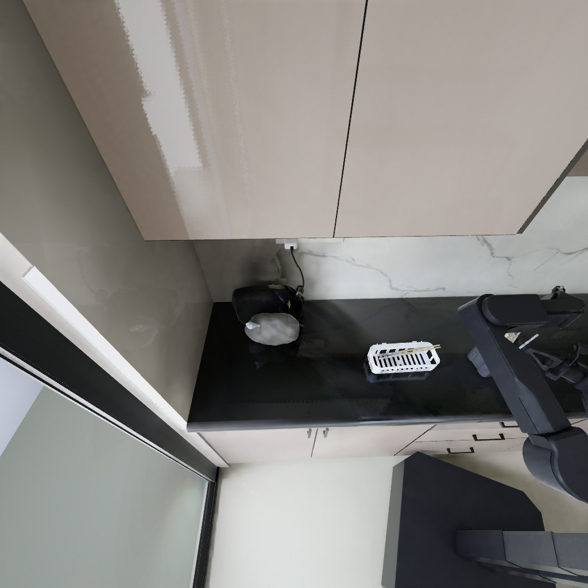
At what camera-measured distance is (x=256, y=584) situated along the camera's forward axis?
3.999 ft

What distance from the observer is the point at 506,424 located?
1.081m

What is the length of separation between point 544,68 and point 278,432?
1218 mm

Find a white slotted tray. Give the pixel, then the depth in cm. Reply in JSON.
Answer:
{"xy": [378, 368], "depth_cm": 98.2}

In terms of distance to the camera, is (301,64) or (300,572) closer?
(301,64)

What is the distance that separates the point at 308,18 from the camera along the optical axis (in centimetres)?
38.1

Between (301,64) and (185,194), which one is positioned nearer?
(301,64)

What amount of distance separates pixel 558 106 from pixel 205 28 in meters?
0.612

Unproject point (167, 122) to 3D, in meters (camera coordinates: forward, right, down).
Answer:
(0.470, -0.226, -0.307)

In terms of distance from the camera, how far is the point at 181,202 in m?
0.585

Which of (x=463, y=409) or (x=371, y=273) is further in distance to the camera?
(x=371, y=273)

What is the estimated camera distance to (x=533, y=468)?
621 millimetres

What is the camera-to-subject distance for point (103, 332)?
0.505m

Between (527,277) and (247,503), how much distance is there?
1.802m

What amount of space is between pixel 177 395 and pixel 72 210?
610 millimetres

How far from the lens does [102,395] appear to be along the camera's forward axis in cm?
59.2

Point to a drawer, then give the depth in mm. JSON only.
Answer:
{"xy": [496, 431], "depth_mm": 1169}

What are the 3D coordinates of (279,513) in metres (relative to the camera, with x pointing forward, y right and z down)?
(1.390, -0.074, 1.156)

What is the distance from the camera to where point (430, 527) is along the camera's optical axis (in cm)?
116.9
